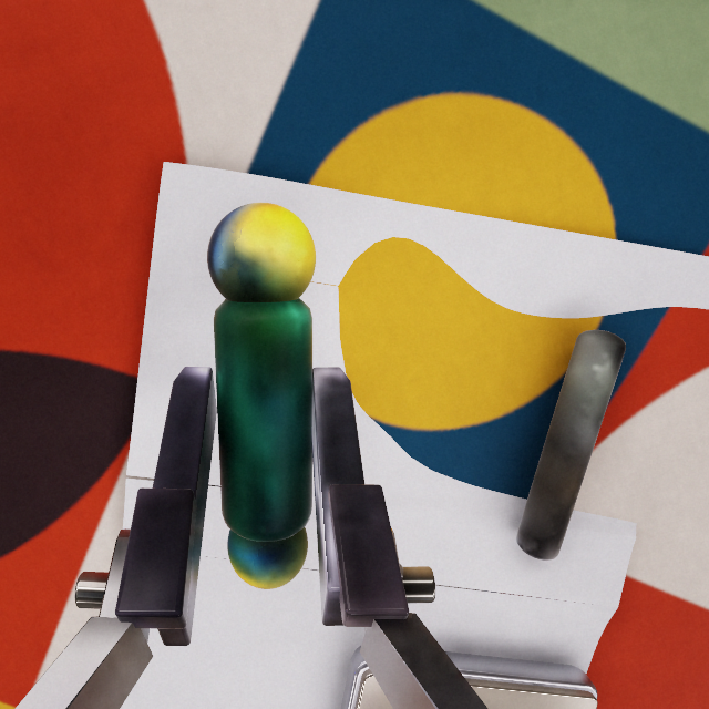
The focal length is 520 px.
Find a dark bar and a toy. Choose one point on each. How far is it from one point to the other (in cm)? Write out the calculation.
Dark bar: pixel (572, 448), depth ≈ 19.0 cm
Toy: pixel (269, 461), depth ≈ 12.4 cm
Offset across the image ≈ 10.9 cm
Depth offset = 19.0 - 12.4 = 6.6 cm
Straight-line distance = √(offset across the image² + depth offset²) = √(10.9² + 6.6²) = 12.7 cm
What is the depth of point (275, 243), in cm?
11.3
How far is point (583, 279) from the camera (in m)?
0.194
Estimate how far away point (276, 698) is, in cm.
23.4
